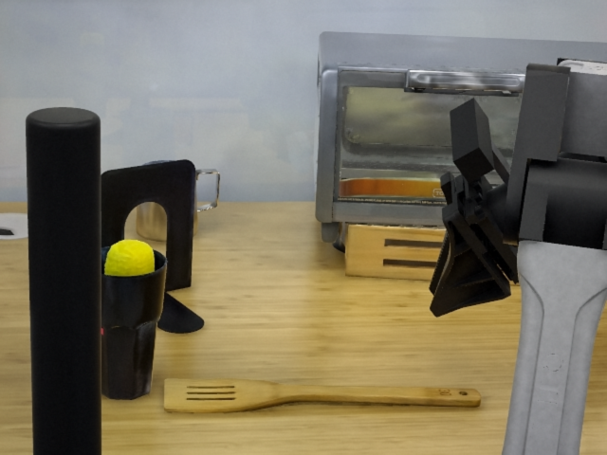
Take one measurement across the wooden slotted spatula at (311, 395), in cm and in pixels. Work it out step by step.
True size ≈ 29.9 cm
Edge pixels: (164, 395), (480, 395)
Apparent size = 480 - 164 = 316 px
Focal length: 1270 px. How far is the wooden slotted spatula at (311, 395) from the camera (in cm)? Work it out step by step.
Distance = focal length × true size / apparent size = 1270 × 29.9 / 316 = 120.2 cm
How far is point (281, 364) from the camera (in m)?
1.271
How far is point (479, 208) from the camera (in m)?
1.092
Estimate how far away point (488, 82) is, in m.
1.389
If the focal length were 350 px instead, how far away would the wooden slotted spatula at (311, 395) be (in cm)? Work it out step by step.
Distance = focal length × true size / apparent size = 350 × 29.9 / 316 = 33.1 cm
